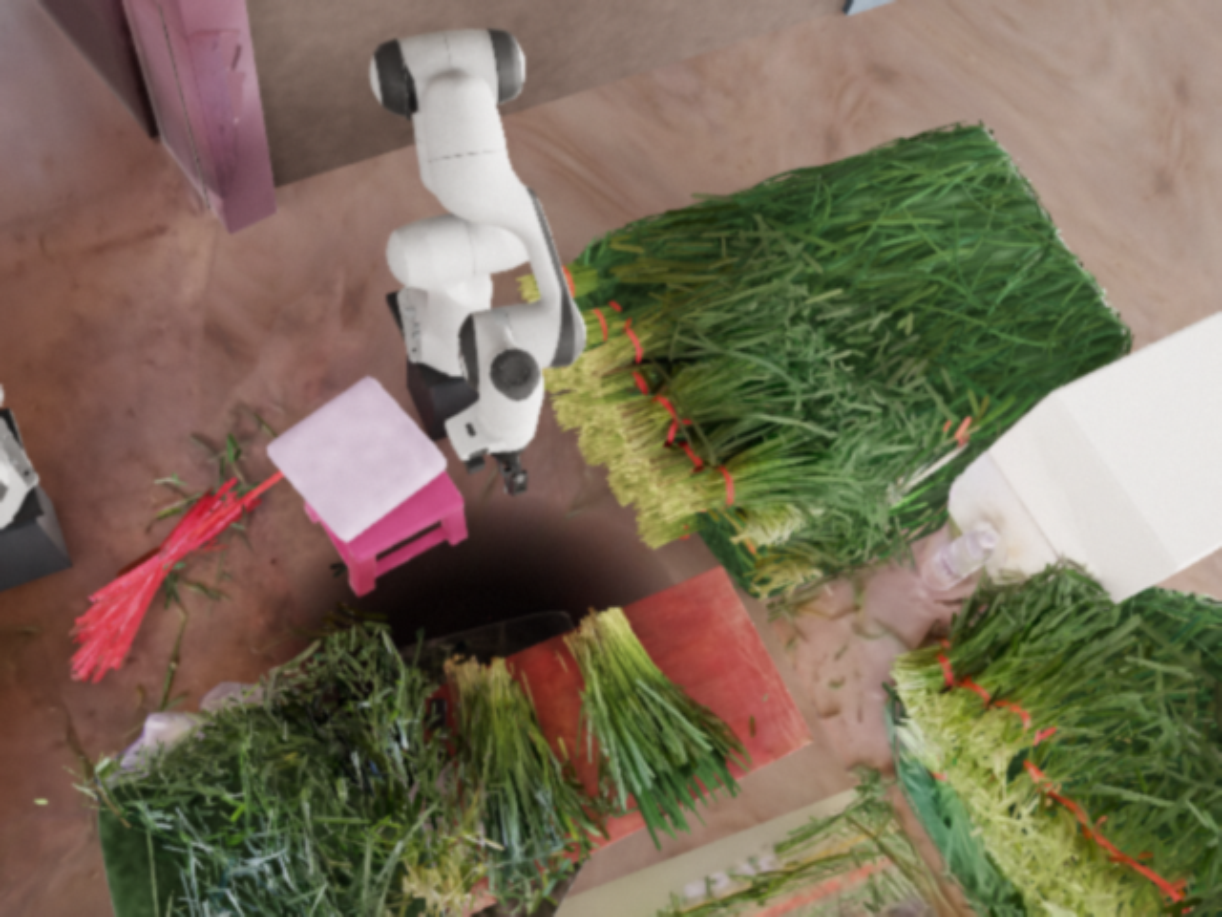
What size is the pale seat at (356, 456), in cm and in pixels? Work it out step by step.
Real size ~ 24.1 cm
Edge pixels: (303, 496), (408, 418)
Size in pixels = sqrt((408 - 303)**2 + (496 - 418)**2) = 131 px
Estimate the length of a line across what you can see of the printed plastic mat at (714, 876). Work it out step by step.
Real size ~ 9.6 cm
Edge pixels: (703, 846), (723, 897)
Size in pixels = sqrt((723 - 703)**2 + (897 - 846)**2) = 55 px
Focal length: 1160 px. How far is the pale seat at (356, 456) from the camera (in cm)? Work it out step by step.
Distance from the camera = focal length * real size / size in pixels = 1160 * 24.1 / 131 = 213.4 cm
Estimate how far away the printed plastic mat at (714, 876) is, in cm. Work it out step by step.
Distance from the camera = focal length * real size / size in pixels = 1160 * 9.6 / 55 = 202.5 cm
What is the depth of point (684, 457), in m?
2.169
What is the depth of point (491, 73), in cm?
162.9
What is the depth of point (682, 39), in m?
2.874
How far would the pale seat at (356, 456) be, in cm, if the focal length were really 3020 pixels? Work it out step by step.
Distance from the camera = focal length * real size / size in pixels = 3020 * 24.1 / 131 = 555.6 cm
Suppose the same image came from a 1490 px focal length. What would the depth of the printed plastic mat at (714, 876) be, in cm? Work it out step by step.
Distance from the camera = focal length * real size / size in pixels = 1490 * 9.6 / 55 = 260.1 cm
